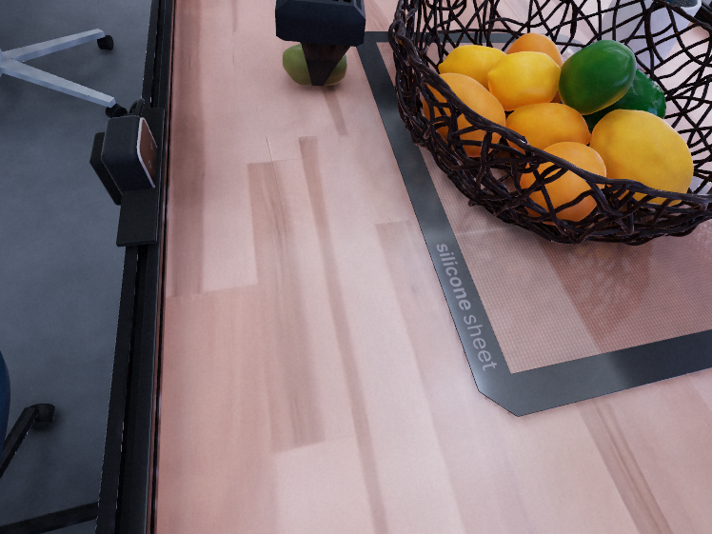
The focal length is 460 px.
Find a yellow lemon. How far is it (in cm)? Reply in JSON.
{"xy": [505, 83], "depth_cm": 37.7}
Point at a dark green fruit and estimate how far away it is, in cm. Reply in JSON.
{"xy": [597, 87], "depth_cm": 35.6}
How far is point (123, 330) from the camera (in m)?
0.249
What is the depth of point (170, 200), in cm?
33.4
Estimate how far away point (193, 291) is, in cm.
29.2
